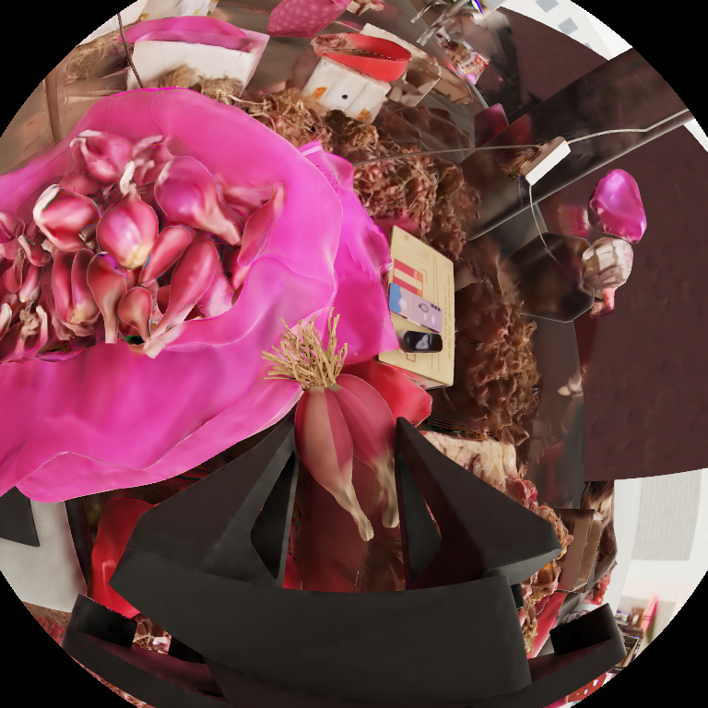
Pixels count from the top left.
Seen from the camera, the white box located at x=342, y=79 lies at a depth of 0.84 metres.
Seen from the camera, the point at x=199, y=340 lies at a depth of 0.12 metres.
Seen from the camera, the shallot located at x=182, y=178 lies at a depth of 0.12 metres.
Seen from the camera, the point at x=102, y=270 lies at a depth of 0.10 metres.
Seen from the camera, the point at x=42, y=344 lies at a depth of 0.11 metres.
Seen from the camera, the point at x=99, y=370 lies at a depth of 0.11 metres.
